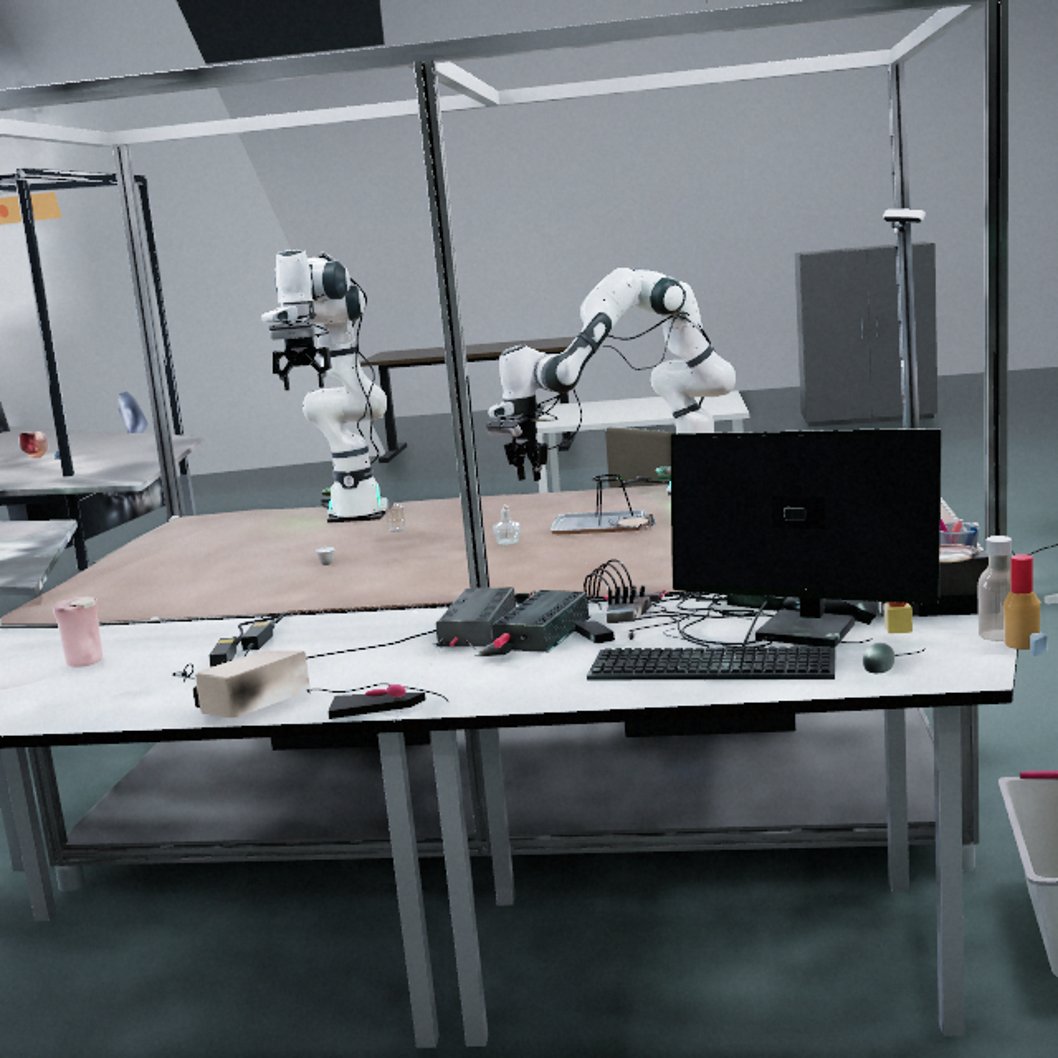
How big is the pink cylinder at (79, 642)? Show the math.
Physical size ≈ 15.0 cm
Endpoints: (74, 598), (82, 667)
Apparent size = √((82 - 74)² + (667 - 598)²) = 69 px
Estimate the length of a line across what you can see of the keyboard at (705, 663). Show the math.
Physical size ≈ 45.0 cm
Endpoints: (592, 665), (834, 662)
Apparent size = √((834 - 592)² + (665 - 662)²) = 242 px
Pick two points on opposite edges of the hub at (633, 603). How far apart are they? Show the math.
Physical size ≈ 9.5 cm
Endpoints: (606, 606), (649, 602)
Apparent size = √((649 - 606)² + (606 - 602)²) = 43 px
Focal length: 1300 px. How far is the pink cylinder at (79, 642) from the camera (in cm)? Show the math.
Distance = focal length · physical size / apparent size = 1300 · 15.0 / 69 = 282.6 cm
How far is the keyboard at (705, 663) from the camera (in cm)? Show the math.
Distance = focal length · physical size / apparent size = 1300 · 45.0 / 242 = 241.7 cm
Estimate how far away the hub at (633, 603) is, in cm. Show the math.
Distance = focal length · physical size / apparent size = 1300 · 9.5 / 43 = 287.2 cm
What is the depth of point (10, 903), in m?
3.314
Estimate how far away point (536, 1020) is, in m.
2.627
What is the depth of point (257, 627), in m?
2.865
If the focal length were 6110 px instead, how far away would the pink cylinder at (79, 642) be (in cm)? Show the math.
Distance = focal length · physical size / apparent size = 6110 · 15.0 / 69 = 1328.3 cm
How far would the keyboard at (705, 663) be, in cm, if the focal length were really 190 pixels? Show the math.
Distance = focal length · physical size / apparent size = 190 · 45.0 / 242 = 35.3 cm
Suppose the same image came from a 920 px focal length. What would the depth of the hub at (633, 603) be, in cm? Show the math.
Distance = focal length · physical size / apparent size = 920 · 9.5 / 43 = 203.3 cm
